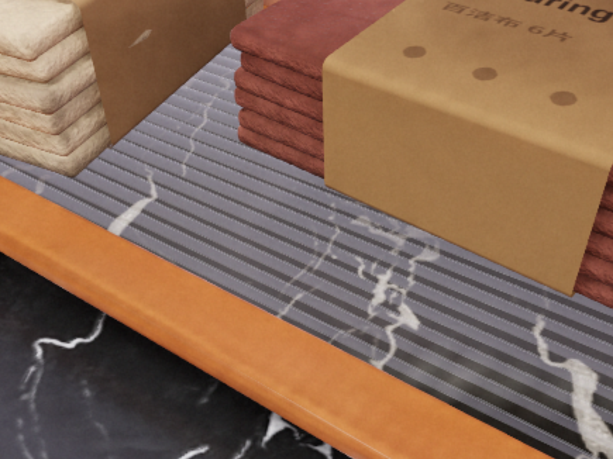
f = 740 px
Q1. Has the reddish-brown rectangular pack near x=530, y=130 got more than 3 in of space between it and the camera? (yes/no)
A1. Yes

Q2. Report the depth value at the point at x=206, y=13. Measure in inches.
A2. Its depth is about 11.0 in.

Q3. Please estimate how far the reddish-brown rectangular pack near x=530, y=130 lies from the point at x=206, y=13. Measure in inches.
A3. Close to 5.9 in.

Q4. Depth of the point at x=69, y=90 from the viewer in inches?
A4. Around 8.7 in.

Q5. Could you estimate how far the point at x=164, y=386 is from the camera in inches?
A5. Its depth is about 7.8 in.

Q6. The point at x=606, y=48 is how far from the camera in inches?
A6. About 7.7 in from the camera.

Q7. Give me the range from the camera to the point at x=234, y=31. Measure in inches.
A7. Somewhere near 8.7 in.

Q8. The point at x=81, y=387 — depth in inches?
A8. About 7.7 in.

